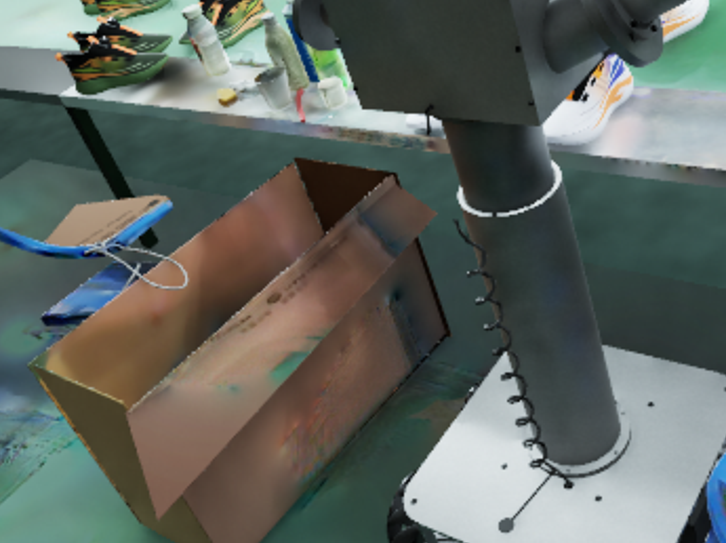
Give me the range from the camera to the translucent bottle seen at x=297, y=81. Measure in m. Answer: 2.07 m
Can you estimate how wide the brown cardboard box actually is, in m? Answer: 0.60 m
